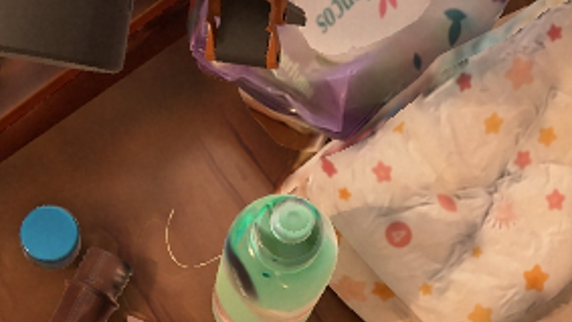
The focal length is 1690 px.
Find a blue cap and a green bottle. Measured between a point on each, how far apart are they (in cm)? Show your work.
Blue cap: pixel (61, 229), depth ~ 91.3 cm
Green bottle: pixel (249, 312), depth ~ 84.0 cm
Offset in the image plane ~ 11.2 cm
Depth offset = 91.3 - 84.0 = 7.3 cm
Total distance = sqrt(offset in the image plane**2 + depth offset**2) = sqrt(11.2**2 + 7.3**2) = 13.4 cm
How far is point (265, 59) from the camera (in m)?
0.720
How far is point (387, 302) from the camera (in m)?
0.909
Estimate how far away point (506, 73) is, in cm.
89.2
